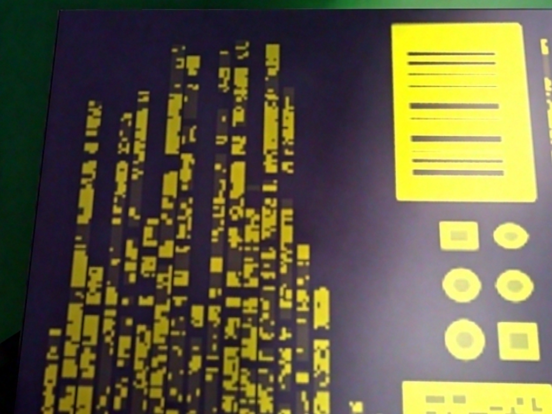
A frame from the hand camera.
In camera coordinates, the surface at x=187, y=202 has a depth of 8.7 centimeters.
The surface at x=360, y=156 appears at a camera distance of 8.8 centimeters.
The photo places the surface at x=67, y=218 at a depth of 8.7 centimeters.
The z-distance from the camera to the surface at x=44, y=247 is 8.6 centimeters.
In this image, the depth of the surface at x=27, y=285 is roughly 8.8 centimeters.
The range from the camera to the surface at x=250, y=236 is 8.5 centimeters.
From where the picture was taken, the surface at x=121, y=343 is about 8.3 centimeters away.
